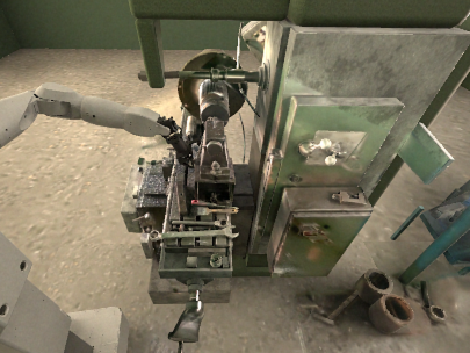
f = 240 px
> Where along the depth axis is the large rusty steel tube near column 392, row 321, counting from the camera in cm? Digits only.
145.9
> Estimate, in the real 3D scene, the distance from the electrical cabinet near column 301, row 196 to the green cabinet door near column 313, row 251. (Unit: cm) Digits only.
32.1
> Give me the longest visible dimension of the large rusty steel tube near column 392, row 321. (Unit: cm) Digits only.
25.0
